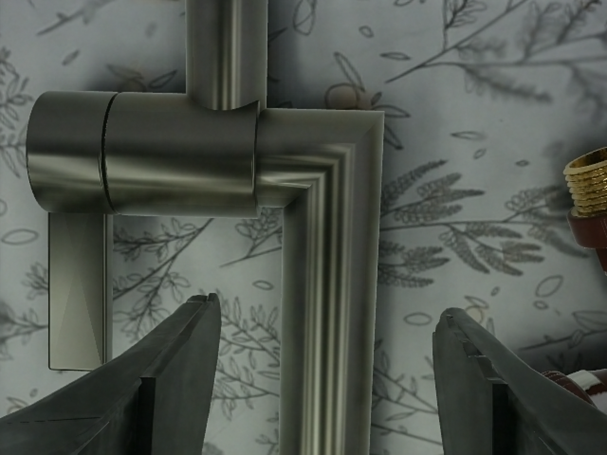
For the fingers to line up with the grey metal faucet seen at [222, 106], the hand should shift 28 mm to the left.
Seen from the wrist camera, the point at [281, 126] is offset from the fingertips by 13 mm to the left.
The left-right offset of the point at [449, 59] with respect to the end effector is 32 mm to the right.
